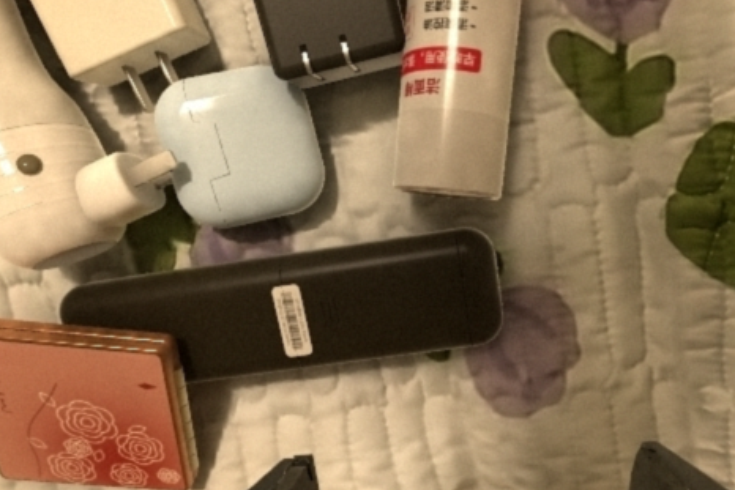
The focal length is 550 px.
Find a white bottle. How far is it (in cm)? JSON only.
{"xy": [442, 30], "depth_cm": 16.2}
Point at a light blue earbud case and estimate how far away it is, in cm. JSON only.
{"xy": [265, 169], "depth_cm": 18.7}
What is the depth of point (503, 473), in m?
0.211
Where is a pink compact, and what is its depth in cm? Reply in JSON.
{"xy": [123, 426], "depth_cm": 19.4}
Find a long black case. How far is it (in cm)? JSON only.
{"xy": [251, 304], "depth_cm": 18.6}
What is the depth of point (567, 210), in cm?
19.5
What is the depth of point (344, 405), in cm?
21.8
